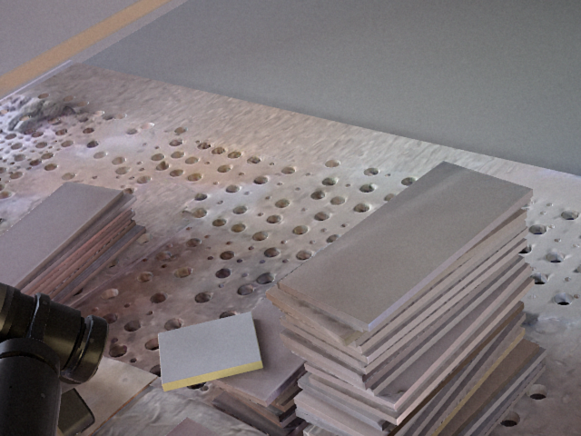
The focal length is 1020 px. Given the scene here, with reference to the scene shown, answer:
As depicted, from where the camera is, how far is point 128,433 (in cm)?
123.1

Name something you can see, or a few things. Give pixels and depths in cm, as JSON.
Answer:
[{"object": "flat slab", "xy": [370, 391], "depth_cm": 105.4}]

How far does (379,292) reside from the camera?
39.29 inches

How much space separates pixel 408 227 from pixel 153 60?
1.367 m

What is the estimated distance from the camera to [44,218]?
5.369ft

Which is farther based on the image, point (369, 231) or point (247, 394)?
point (247, 394)

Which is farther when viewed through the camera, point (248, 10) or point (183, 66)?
point (248, 10)

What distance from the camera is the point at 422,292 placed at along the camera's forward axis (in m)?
1.032

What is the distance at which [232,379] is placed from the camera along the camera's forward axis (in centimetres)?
119.4

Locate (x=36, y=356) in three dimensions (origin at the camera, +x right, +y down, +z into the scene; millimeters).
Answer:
(-205, 112, 821)

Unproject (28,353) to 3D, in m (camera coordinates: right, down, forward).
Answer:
(-0.211, 0.109, 0.819)

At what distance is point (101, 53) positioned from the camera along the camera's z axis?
2412 mm

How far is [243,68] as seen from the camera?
86.78 inches

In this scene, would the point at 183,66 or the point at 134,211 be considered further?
the point at 183,66

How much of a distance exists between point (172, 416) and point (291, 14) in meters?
1.385

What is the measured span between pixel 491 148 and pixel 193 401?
765mm

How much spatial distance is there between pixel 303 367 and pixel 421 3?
1.357m

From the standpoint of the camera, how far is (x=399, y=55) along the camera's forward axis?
2.127 meters
